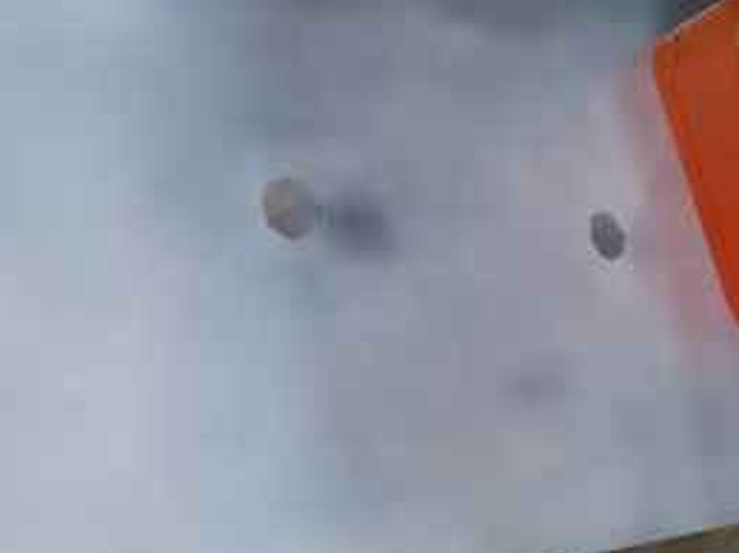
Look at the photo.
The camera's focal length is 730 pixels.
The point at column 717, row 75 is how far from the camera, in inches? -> 3.8 inches or so.
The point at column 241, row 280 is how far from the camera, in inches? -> 2.3 inches or so.
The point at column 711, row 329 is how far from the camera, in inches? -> 3.7 inches or so.
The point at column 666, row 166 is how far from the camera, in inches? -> 3.8 inches or so.
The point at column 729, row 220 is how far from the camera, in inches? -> 3.8 inches or so.
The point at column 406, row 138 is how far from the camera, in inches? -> 2.9 inches or so.
